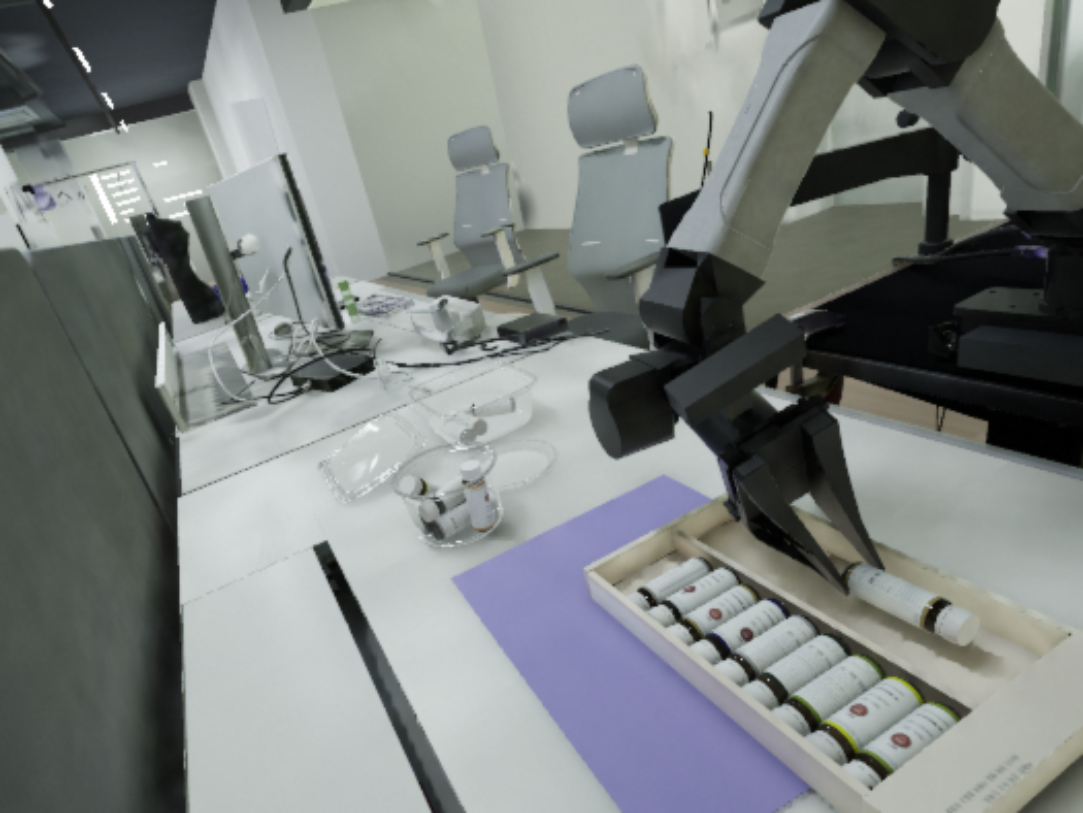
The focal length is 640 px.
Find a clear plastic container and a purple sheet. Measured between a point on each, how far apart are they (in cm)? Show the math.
Clear plastic container: at (388, 444), depth ~ 89.5 cm
Purple sheet: at (609, 702), depth ~ 44.6 cm
Difference across the image ~ 26.8 cm
Depth difference = 89.5 - 44.6 = 44.9 cm
Total distance = sqrt(difference across the image**2 + depth difference**2) = sqrt(26.8**2 + 44.9**2) = 52.3 cm
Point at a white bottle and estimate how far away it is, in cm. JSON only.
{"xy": [879, 591], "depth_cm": 43.2}
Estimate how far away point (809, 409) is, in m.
0.445
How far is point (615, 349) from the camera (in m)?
1.095
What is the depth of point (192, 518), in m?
0.916
